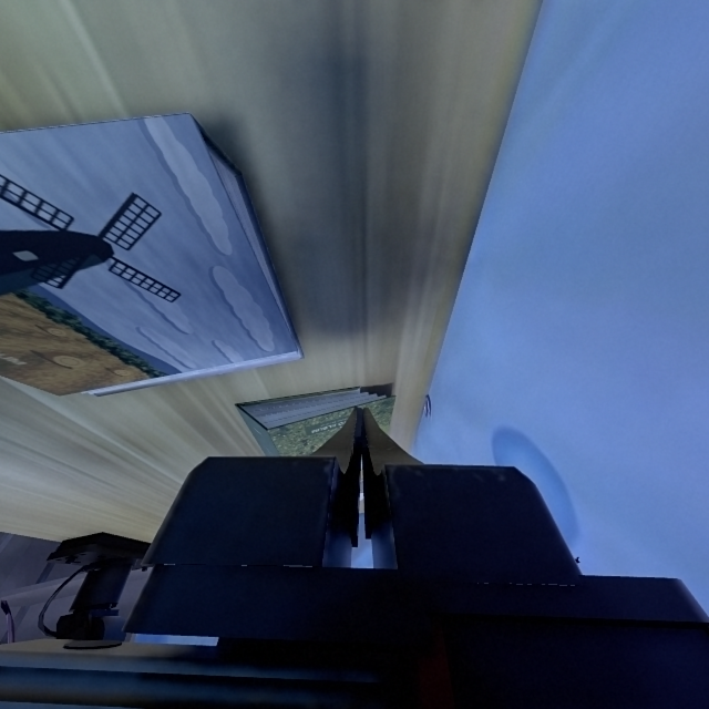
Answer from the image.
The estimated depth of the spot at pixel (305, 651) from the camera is 2.8 cm.
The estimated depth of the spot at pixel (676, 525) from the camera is 6.7 cm.
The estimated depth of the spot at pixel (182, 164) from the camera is 7.8 cm.
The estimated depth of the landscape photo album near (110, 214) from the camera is 8.5 cm.
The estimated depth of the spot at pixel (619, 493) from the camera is 8.1 cm.
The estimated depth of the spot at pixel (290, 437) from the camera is 23.0 cm.
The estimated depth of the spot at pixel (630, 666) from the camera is 2.0 cm.
